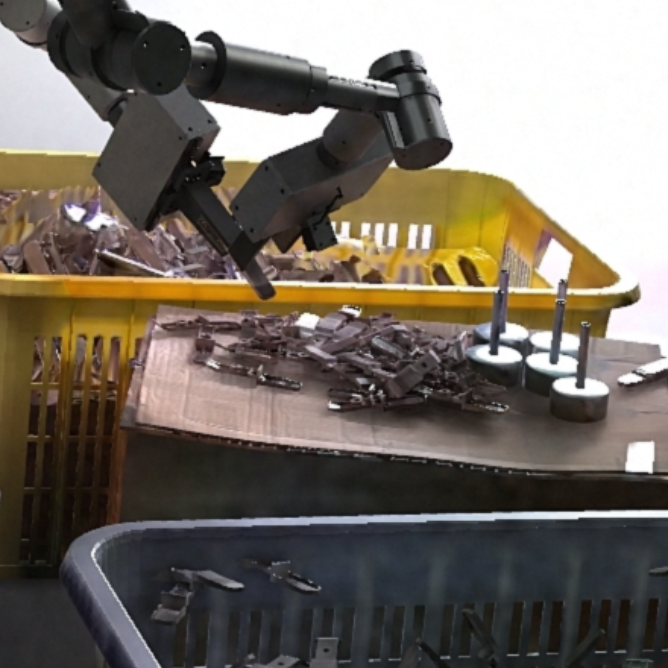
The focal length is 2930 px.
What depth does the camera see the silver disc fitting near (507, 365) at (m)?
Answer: 3.01
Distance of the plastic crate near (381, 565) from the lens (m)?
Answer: 2.52
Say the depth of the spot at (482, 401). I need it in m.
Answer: 2.94
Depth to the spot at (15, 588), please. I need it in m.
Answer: 3.26
